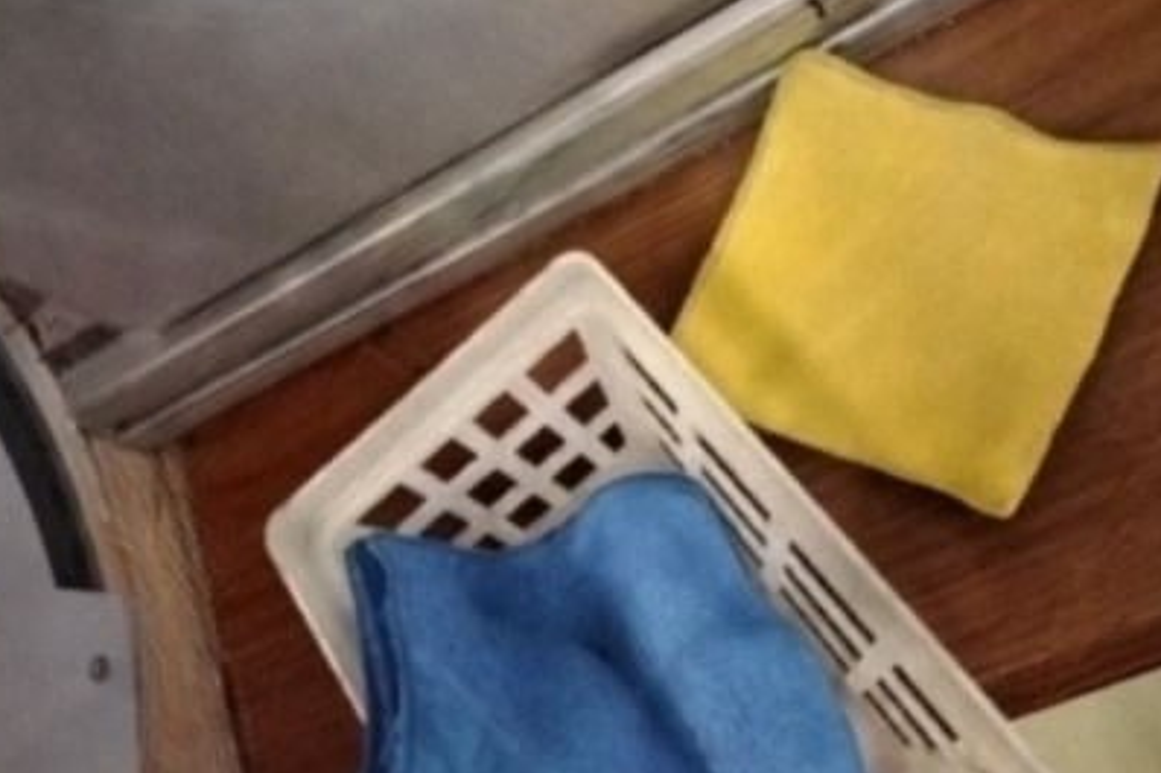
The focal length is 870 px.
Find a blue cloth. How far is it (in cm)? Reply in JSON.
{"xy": [628, 716], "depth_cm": 18.6}
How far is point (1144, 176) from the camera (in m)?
0.205
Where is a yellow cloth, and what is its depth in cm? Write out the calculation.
Location: (911, 243)
Endpoints: (738, 190), (1099, 341)
Size in pixels = sqrt((1099 - 738)^2 + (341 - 190)^2) = 391 px
Actual size: about 9.8 cm
Distance = focal length * actual size / size in pixels = 870 * 9.8 / 391 = 21.8 cm
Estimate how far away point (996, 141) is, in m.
0.220
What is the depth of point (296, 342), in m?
0.272
